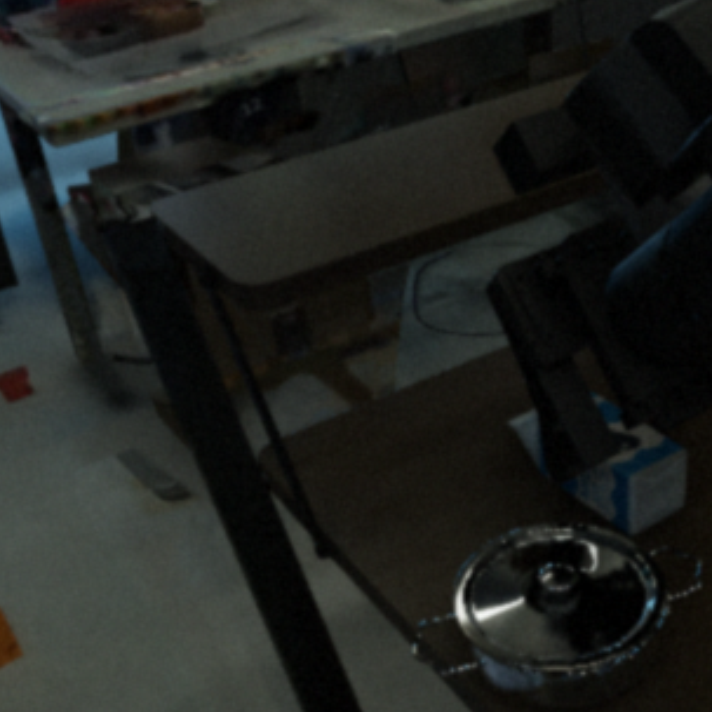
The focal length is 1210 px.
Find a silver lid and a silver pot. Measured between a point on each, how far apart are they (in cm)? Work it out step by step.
Silver lid: at (504, 598), depth ≈ 55.9 cm
Silver pot: at (612, 680), depth ≈ 53.4 cm
Difference across the image ≈ 5.8 cm
Depth difference = 55.9 − 53.4 = 2.5 cm
Distance = √(difference across the image² + depth difference²) = √(5.8² + 2.5²) = 6.3 cm
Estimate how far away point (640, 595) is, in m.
0.558
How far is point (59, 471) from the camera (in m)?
1.918
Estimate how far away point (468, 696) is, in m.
0.561
